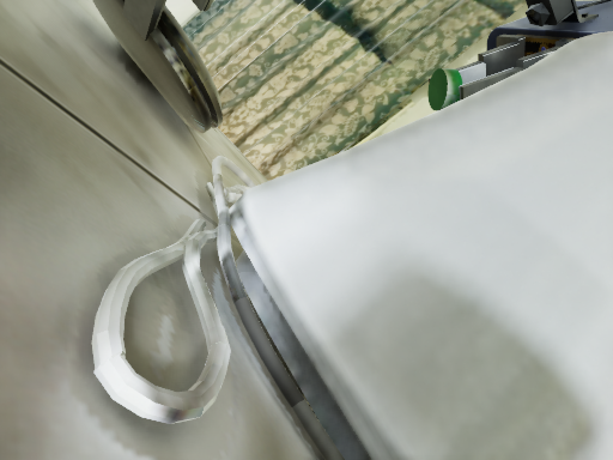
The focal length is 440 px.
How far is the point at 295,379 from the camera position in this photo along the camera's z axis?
0.494 ft

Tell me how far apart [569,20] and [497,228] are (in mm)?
295

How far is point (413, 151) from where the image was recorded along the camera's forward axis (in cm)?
16.5

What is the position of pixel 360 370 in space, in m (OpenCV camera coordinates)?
(0.016, 0.041, 0.128)

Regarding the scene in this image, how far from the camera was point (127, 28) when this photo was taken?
28.0 cm

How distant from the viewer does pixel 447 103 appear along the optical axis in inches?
12.89

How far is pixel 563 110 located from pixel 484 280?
7.2 cm

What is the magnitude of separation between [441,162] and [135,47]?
0.801ft

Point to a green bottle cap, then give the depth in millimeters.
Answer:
(443, 85), 326 millimeters

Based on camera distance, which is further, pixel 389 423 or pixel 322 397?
pixel 322 397

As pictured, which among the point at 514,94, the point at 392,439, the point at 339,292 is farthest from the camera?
the point at 514,94

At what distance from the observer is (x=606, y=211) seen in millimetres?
135

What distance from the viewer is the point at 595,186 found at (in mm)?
139

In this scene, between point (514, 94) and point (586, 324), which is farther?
point (514, 94)

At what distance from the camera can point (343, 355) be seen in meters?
0.13

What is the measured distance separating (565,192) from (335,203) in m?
0.07

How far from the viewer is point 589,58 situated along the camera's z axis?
0.546ft

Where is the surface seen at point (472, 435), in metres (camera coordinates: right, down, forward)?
(0.044, 0.054, 0.115)
